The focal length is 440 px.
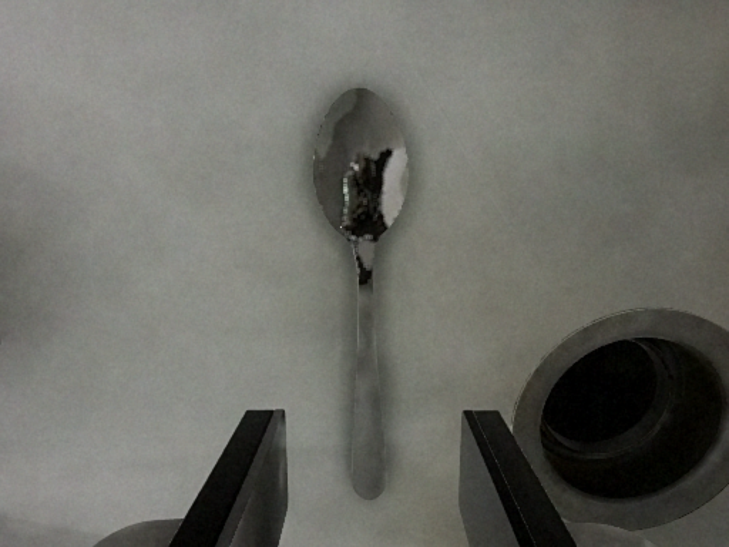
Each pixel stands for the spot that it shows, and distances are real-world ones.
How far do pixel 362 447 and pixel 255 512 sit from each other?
0.450 feet

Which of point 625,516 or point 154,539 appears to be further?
point 625,516

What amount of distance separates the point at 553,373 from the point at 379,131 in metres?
0.132

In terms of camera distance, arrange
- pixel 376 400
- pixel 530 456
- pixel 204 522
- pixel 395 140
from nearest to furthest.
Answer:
1. pixel 204 522
2. pixel 395 140
3. pixel 376 400
4. pixel 530 456

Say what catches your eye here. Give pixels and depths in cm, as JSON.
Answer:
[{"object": "silver utensil", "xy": [373, 173], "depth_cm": 16.8}]

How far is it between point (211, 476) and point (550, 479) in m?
0.200

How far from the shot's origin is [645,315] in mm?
191

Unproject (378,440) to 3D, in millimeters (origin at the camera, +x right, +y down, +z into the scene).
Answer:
(6, 73, 191)

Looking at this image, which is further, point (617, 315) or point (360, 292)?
point (617, 315)

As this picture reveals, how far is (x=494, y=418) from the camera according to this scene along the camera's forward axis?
0.079 meters

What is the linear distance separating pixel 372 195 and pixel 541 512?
13.0 centimetres

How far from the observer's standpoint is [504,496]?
5.9cm

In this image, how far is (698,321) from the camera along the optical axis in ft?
0.629

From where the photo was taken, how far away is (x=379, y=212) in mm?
169

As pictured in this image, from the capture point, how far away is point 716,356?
0.646ft

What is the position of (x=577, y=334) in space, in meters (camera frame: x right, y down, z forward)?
(0.094, 0.027, 0.193)

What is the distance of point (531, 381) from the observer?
0.198 metres

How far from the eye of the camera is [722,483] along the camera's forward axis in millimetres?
211
